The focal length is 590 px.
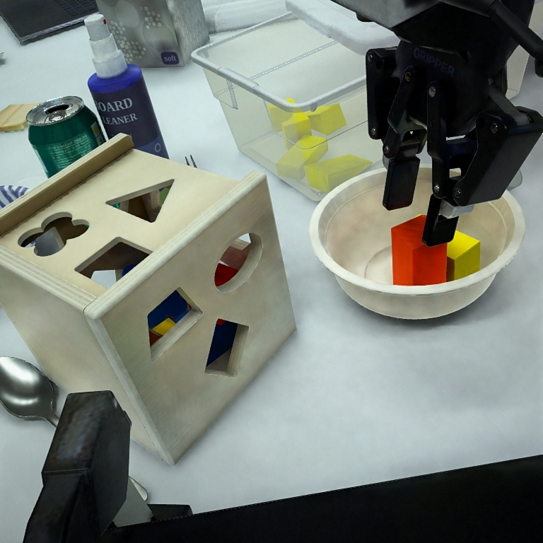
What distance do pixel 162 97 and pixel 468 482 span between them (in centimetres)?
73.3

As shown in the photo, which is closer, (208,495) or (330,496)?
(330,496)

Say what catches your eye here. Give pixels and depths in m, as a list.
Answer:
- spoon (30, 395): 0.446 m
- wooden toy box (187, 401): 0.372 m

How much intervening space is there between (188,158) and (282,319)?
31.8 centimetres

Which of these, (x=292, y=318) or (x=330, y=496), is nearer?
(x=330, y=496)

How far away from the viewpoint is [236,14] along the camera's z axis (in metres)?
0.962

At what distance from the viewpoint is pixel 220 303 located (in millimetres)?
368

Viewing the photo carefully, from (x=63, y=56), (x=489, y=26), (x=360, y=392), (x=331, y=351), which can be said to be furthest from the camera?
(x=63, y=56)

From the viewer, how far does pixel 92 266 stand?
17.51 inches

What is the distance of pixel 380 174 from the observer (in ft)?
1.601

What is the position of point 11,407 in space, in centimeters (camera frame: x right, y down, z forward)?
(-19.2, 10.1, 43.6)

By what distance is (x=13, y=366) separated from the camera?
0.454m

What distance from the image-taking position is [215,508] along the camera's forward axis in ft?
1.174

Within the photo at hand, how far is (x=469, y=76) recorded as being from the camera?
0.314 metres

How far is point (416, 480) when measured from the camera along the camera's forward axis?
7.87 inches

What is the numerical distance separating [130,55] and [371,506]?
855 mm

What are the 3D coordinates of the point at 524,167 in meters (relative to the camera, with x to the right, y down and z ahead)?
(0.242, -0.100, 0.563)
